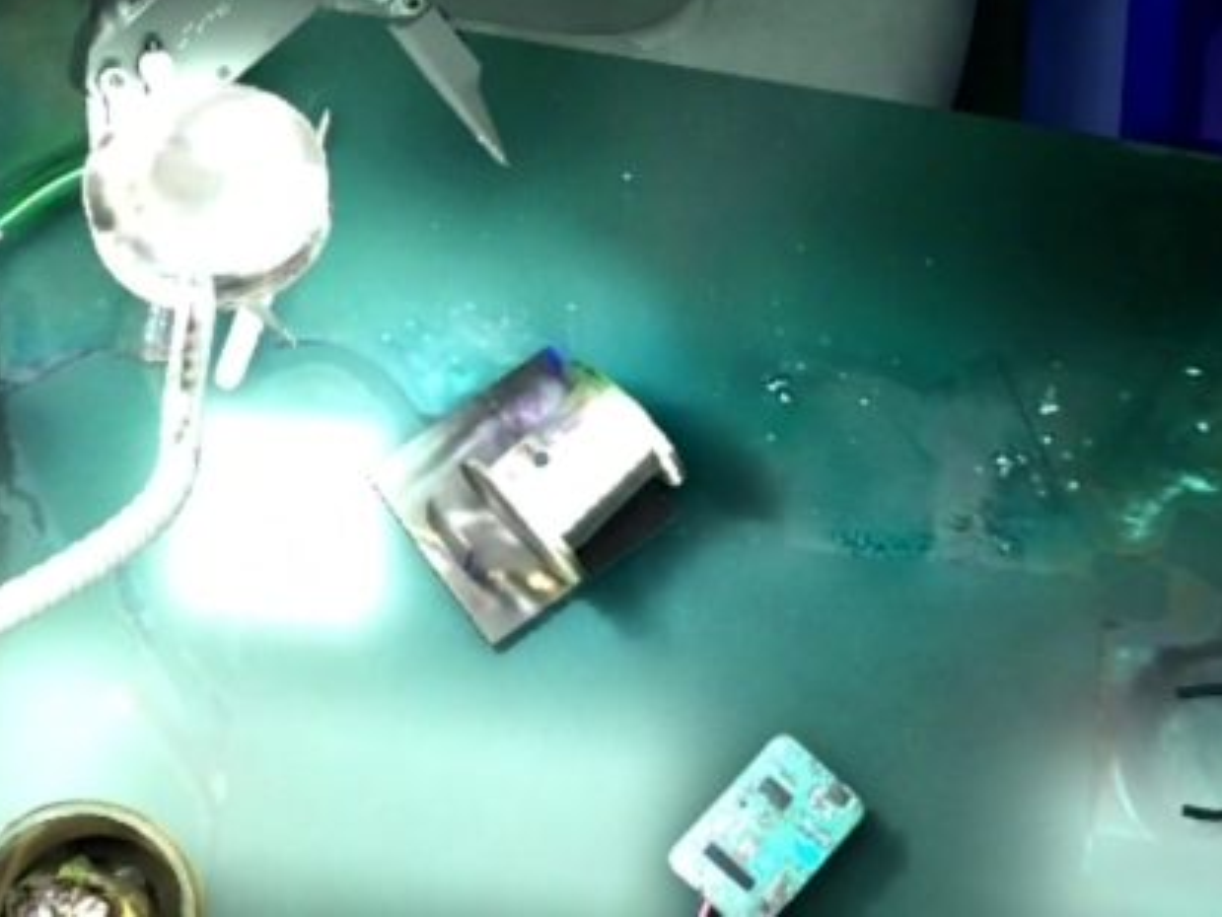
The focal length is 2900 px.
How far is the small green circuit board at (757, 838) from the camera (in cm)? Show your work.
True size ≈ 4.3 cm
Opposite edges: (716, 801), (804, 882)
Size in pixels = √((804 - 716)² + (882 - 801)²) = 120 px
Distance = focal length × true size / size in pixels = 2900 × 4.3 / 120 = 103.9 cm
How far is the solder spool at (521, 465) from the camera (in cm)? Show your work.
True size ≈ 8.0 cm
Opposite edges: (472, 396), (597, 572)
Size in pixels = √((597 - 472)² + (572 - 396)²) = 216 px
Distance = focal length × true size / size in pixels = 2900 × 8.0 / 216 = 107.4 cm
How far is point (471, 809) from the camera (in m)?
1.05
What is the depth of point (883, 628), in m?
1.09
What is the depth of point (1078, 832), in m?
1.08
